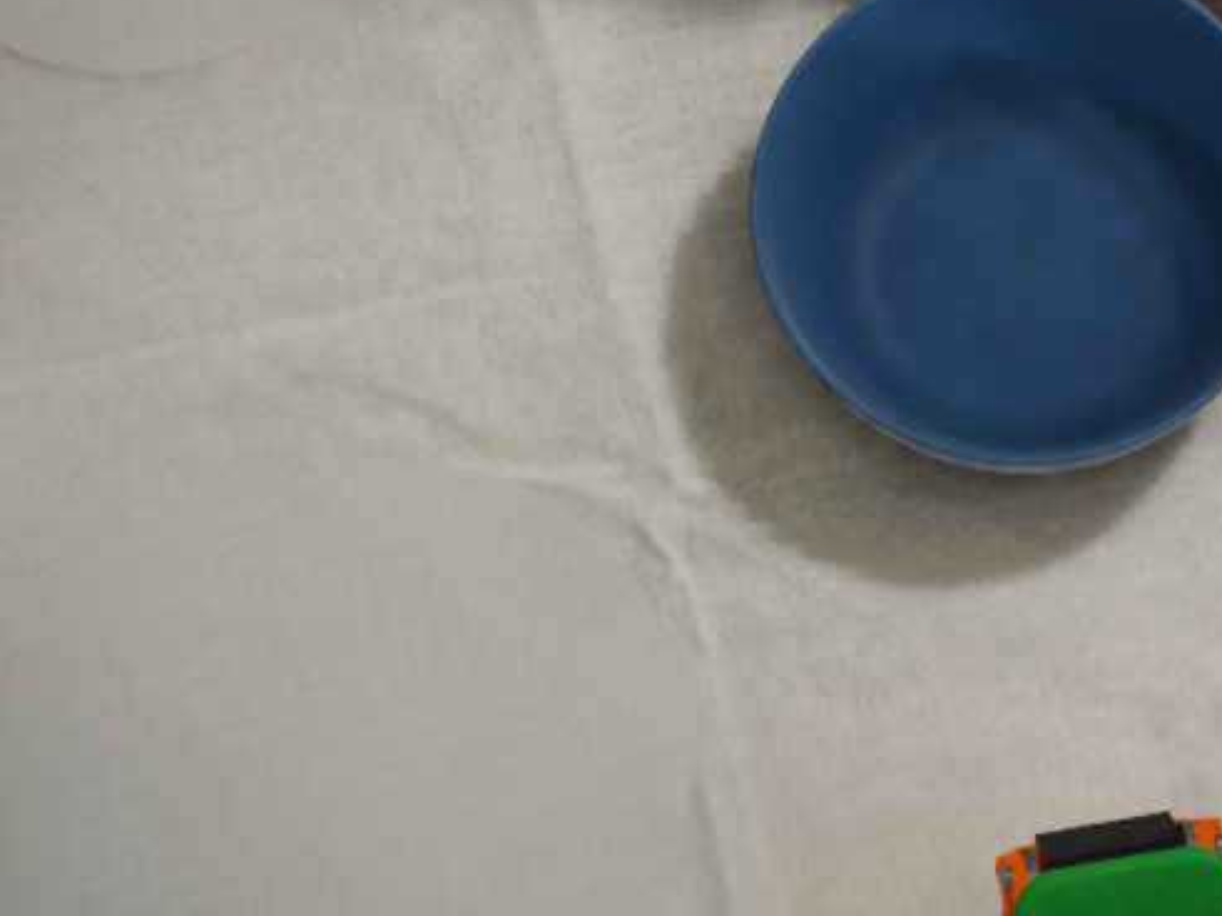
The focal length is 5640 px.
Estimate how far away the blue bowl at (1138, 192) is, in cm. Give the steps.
Physical size ≈ 12.5 cm
Edges: (836, 397), (1216, 17)
Size in pixels = sqrt((1216 - 836)^2 + (397 - 17)^2) = 537 px
Depth = focal length * physical size / size in pixels = 5640 * 12.5 / 537 = 131.3 cm
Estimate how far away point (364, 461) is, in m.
1.33
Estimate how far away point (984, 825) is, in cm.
129.3
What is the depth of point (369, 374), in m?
1.34
